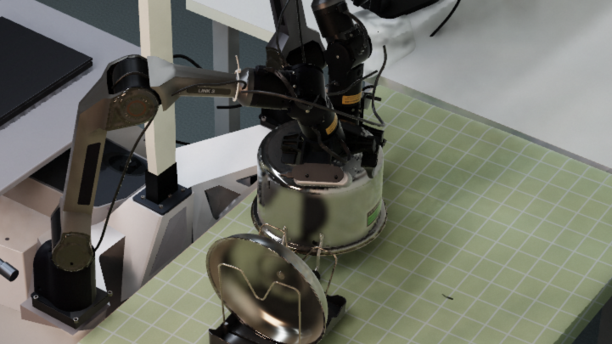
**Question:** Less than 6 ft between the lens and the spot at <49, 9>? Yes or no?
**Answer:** No.

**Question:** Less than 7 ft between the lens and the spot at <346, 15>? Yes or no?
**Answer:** No.

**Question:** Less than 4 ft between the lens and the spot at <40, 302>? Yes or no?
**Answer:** No.

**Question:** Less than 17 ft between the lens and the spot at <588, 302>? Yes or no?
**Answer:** Yes.

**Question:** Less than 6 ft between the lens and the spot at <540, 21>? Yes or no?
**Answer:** No.

